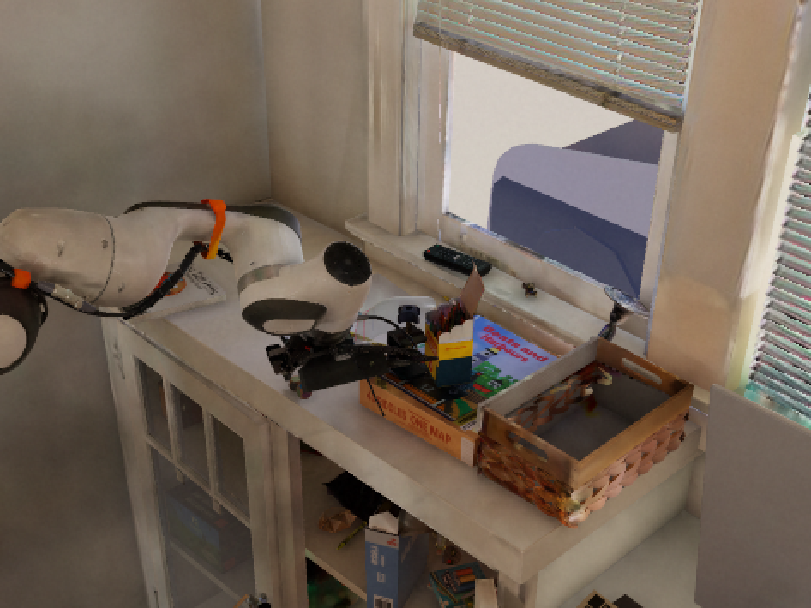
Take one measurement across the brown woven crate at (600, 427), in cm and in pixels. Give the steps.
True size ≈ 22.6 cm
Opposite edges: (538, 370), (628, 486)
Size in pixels = √((628 - 538)² + (486 - 370)²) = 147 px
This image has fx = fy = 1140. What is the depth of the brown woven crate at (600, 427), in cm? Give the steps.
Depth = focal length · true size / size in pixels = 1140 · 22.6 / 147 = 175.3 cm
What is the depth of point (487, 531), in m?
1.633
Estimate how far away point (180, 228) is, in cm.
146.6
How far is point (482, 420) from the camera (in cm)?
167.1
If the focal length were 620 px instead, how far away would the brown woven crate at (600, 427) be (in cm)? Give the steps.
Depth = focal length · true size / size in pixels = 620 · 22.6 / 147 = 95.3 cm
